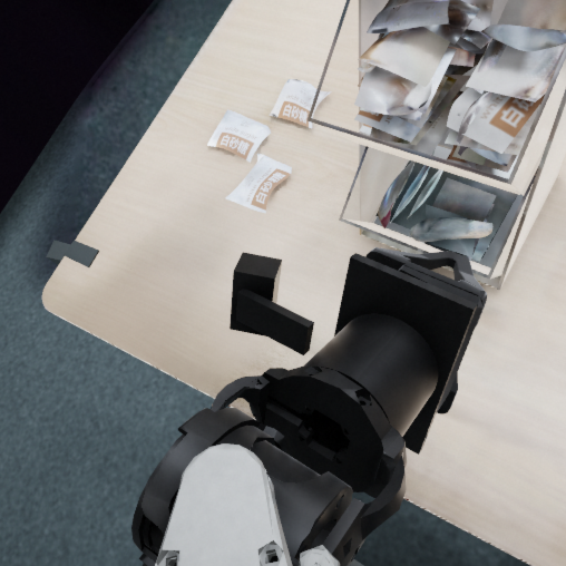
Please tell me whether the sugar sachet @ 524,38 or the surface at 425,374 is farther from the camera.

That's the sugar sachet @ 524,38.

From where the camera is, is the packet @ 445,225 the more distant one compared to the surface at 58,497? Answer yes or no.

No.

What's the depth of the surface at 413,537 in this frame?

It's roughly 41.2 inches from the lens.

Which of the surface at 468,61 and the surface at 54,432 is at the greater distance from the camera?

The surface at 54,432, I'd say.

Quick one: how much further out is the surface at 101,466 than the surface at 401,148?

Around 37.7 inches, I think.

